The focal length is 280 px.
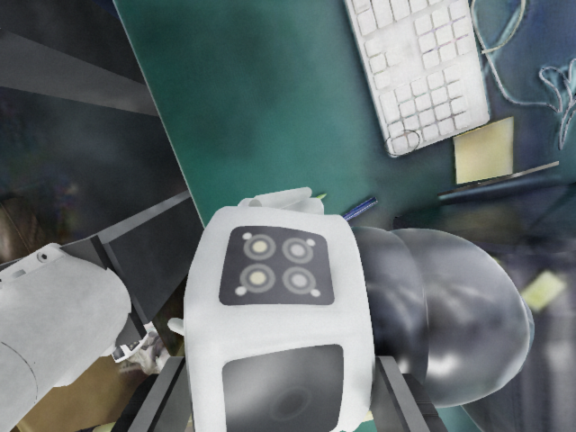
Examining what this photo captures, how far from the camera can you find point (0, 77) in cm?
42.8

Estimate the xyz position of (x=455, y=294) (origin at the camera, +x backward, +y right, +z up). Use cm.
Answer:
(-10.4, 6.4, -3.0)

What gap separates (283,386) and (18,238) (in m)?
1.477

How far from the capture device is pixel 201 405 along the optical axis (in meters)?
0.080

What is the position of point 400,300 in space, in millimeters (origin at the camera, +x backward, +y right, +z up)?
(-102, 42, -31)

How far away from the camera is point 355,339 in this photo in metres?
0.093

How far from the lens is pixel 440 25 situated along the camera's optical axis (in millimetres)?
304

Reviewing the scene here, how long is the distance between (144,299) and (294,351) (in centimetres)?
42.5

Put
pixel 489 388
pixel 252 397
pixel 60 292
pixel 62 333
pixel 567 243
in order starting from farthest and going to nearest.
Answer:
pixel 60 292 → pixel 62 333 → pixel 567 243 → pixel 489 388 → pixel 252 397

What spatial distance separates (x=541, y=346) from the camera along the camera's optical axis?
0.737ft

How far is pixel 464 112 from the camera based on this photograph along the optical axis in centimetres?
32.9

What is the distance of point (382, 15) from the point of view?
30.5 centimetres

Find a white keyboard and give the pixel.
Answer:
(408,88)

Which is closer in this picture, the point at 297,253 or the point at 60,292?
the point at 297,253

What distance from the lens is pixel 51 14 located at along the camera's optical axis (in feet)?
1.358

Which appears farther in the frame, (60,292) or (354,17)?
(60,292)

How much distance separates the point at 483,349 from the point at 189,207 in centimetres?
68.0

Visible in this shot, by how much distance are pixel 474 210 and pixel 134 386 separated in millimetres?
1286

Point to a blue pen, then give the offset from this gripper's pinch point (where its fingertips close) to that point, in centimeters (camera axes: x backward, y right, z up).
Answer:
[356, 211], offset (-26.9, 9.5, 6.4)
